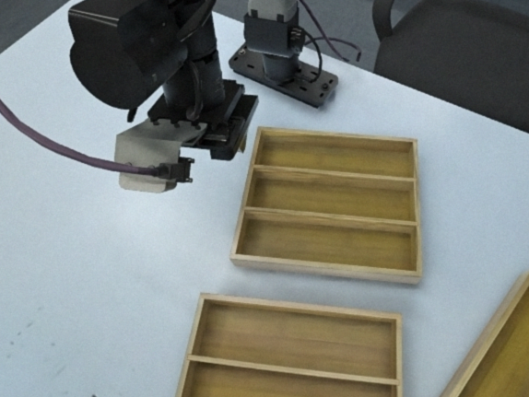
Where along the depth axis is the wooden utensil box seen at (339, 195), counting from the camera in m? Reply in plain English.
About 0.594 metres from the camera.

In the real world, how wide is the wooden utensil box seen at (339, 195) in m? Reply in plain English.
roughly 0.252 metres

